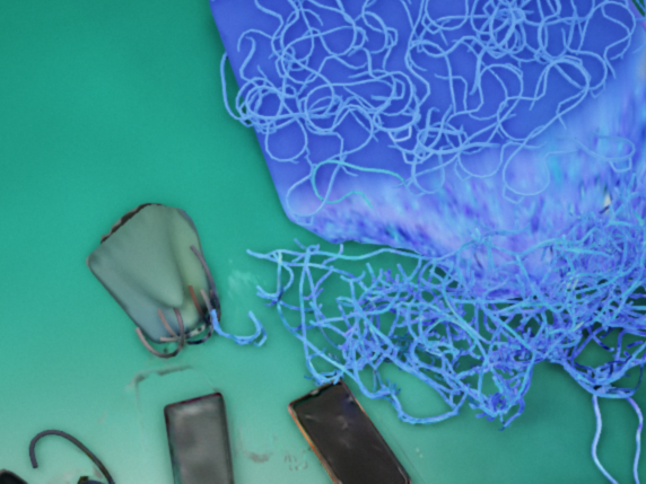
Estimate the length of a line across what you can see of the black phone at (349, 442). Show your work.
Actual size ≈ 8.1 cm
Edges: (321, 463), (374, 426)
Apparent size = √((374 − 321)² + (463 − 426)²) = 65 px
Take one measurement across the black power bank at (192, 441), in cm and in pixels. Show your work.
Actual size ≈ 7.1 cm
Edges: (168, 444), (228, 437)
Apparent size = √((228 − 168)² + (444 − 437)²) = 60 px
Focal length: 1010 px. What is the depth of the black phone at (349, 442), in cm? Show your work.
Distance = focal length × actual size / apparent size = 1010 × 8.1 / 65 = 125.9 cm
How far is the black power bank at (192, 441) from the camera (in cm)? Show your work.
Distance = focal length × actual size / apparent size = 1010 × 7.1 / 60 = 119.5 cm
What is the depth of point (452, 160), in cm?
127.1
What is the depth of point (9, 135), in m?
1.350
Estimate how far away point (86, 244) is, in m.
1.301
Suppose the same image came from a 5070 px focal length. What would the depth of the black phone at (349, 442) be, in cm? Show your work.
Distance = focal length × actual size / apparent size = 5070 × 8.1 / 65 = 631.8 cm
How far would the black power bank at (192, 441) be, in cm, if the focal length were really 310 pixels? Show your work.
Distance = focal length × actual size / apparent size = 310 × 7.1 / 60 = 36.7 cm
